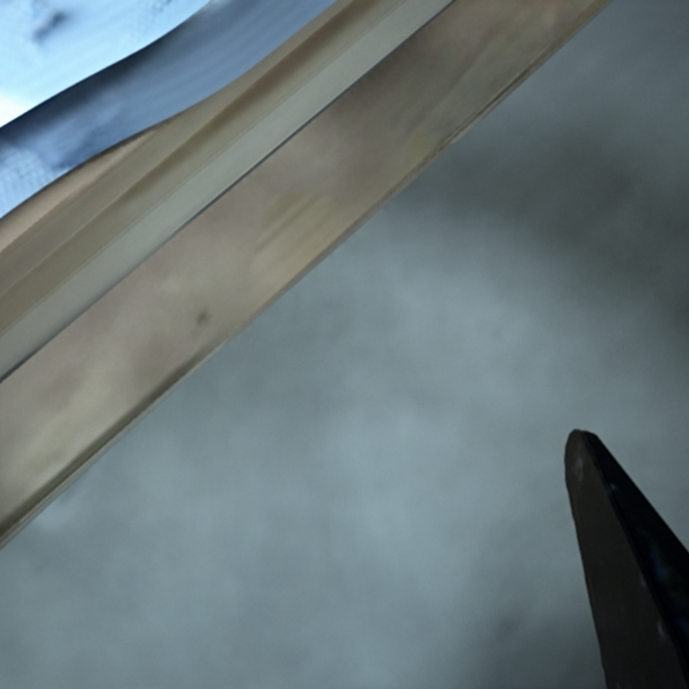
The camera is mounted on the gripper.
Please estimate how far the surface at column 221, row 19 lies ahead of the gripper tips along its pointing axis.

Approximately 2.9 inches

Left or right: which way must the jaws travel to line up with the surface at column 325, row 5?

Right

How far forward, along the gripper's axis, is the surface at column 325, row 5 from the tips of the jaws?

Approximately 3.0 inches

